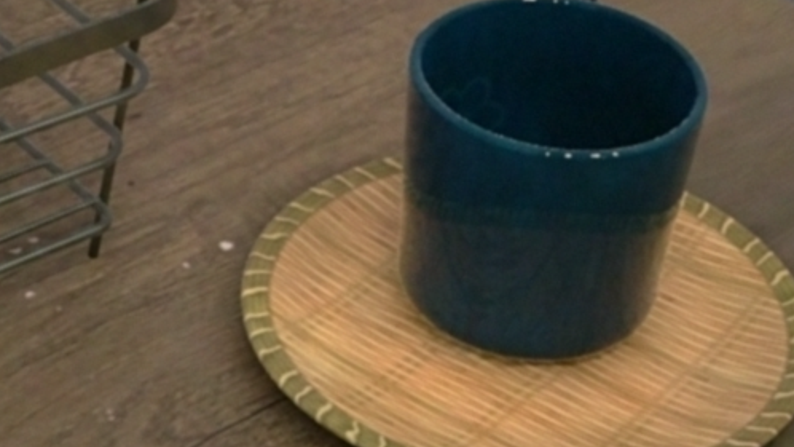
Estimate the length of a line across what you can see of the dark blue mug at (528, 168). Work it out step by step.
Real size ~ 8.7 cm
Endpoints: (401, 161), (688, 178)
Apparent size = sqrt((688 - 401)**2 + (178 - 161)**2) = 288 px
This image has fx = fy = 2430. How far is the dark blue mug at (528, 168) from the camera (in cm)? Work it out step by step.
Depth = focal length * real size / apparent size = 2430 * 8.7 / 288 = 73.4 cm
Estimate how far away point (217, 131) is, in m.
0.872
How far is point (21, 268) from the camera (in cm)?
80.1
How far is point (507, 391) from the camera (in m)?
0.747
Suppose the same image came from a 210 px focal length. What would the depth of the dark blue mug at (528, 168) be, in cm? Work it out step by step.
Depth = focal length * real size / apparent size = 210 * 8.7 / 288 = 6.3 cm
